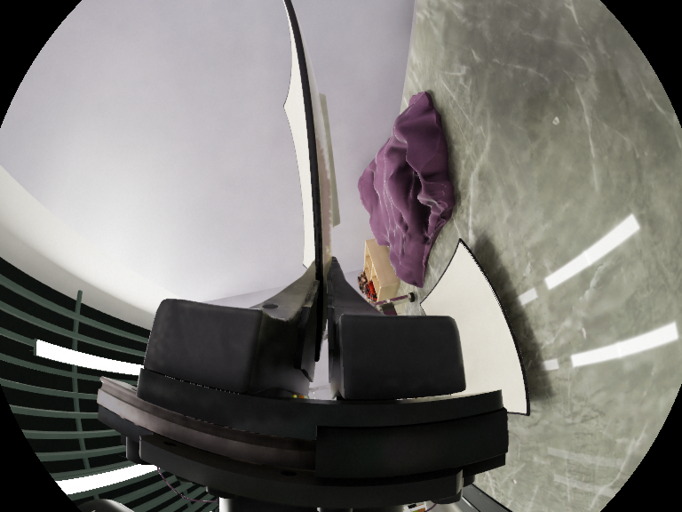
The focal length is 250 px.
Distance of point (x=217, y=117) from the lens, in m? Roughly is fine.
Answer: 0.34 meters, roughly.
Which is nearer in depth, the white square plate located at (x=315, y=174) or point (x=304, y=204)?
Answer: Pretty sure it's the white square plate located at (x=315, y=174).
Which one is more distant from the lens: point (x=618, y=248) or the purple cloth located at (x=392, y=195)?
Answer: My answer is the purple cloth located at (x=392, y=195).
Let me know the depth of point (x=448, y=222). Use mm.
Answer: Depth: 347 millimeters.
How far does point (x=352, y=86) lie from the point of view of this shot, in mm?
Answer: Its depth is about 359 millimeters.
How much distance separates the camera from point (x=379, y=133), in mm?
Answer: Approximately 478 millimeters.
